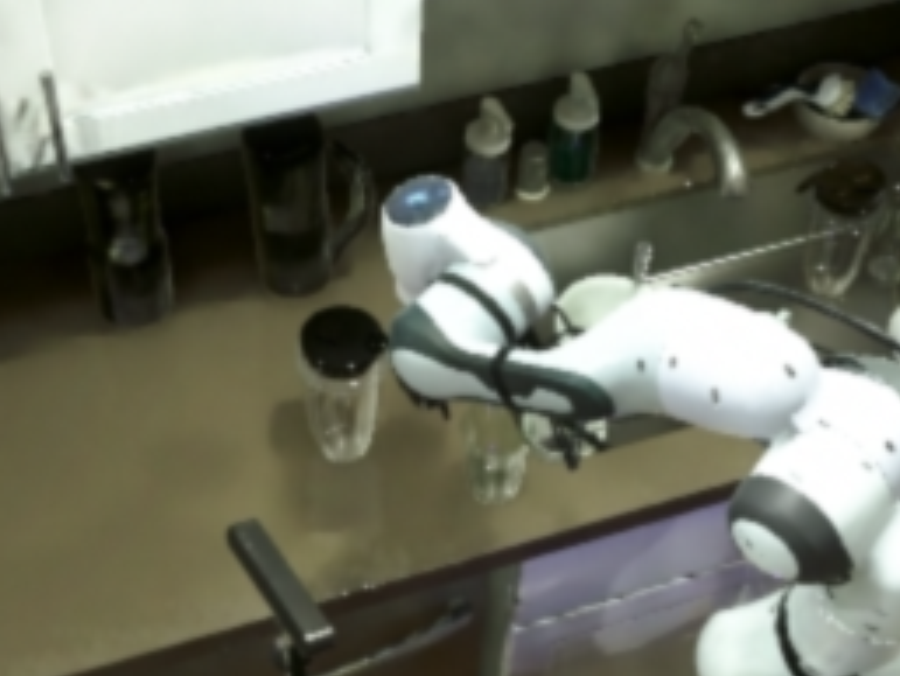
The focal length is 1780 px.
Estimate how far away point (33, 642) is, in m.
1.986
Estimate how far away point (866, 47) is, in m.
2.621
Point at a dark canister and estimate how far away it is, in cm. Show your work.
Position in the image: (110, 218)
Edge pixels: (88, 247), (163, 234)
Span in pixels = √((163 − 88)² + (247 − 234)²) = 76 px
Real span ≈ 9.4 cm
Depth = focal length × real span / span in pixels = 1780 × 9.4 / 76 = 220.2 cm
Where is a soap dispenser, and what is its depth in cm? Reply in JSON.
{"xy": [576, 148], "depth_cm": 240.5}
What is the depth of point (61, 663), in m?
1.971
